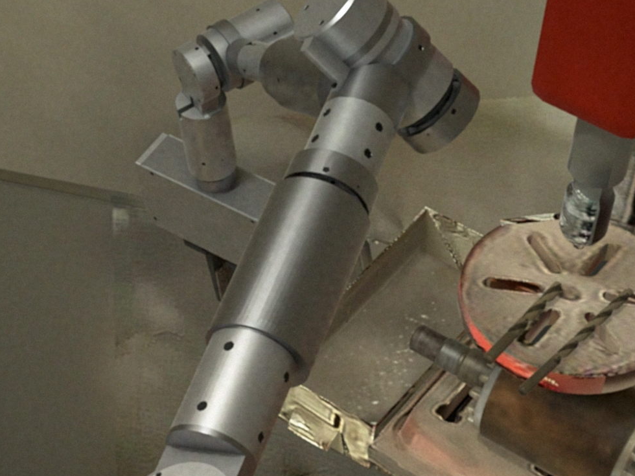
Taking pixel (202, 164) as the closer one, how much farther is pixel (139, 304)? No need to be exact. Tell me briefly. It's 0.9 m farther away.
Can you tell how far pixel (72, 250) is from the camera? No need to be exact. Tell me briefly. It's roughly 2.6 m from the lens.
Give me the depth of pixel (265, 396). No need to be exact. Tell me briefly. I'd say 1.1 m.
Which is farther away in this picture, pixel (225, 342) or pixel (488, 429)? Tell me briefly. The more distant is pixel (488, 429).
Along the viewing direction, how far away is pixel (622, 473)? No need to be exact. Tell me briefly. Its depth is about 1.7 m.
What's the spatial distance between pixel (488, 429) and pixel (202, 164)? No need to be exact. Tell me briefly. ~0.4 m
